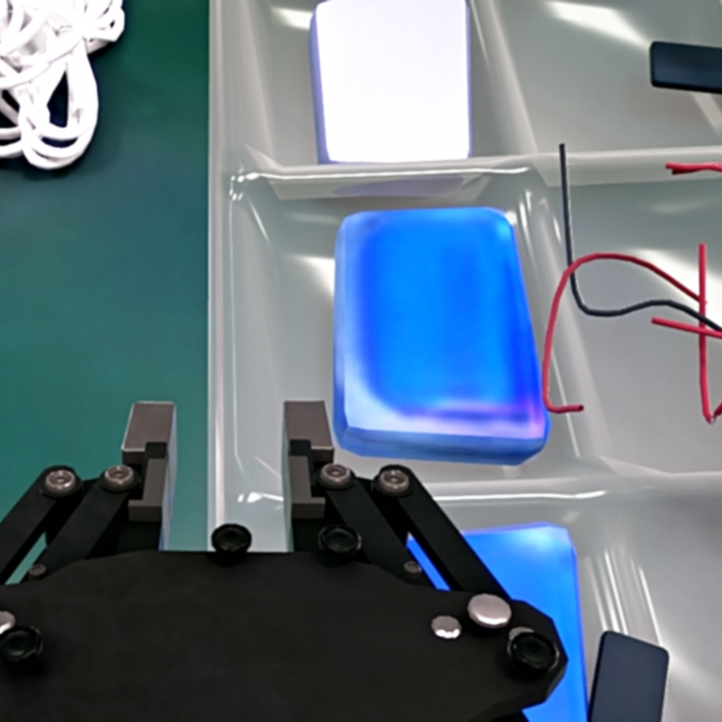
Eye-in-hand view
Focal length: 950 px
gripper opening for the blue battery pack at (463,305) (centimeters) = 5.3
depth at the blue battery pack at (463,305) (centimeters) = 25.7
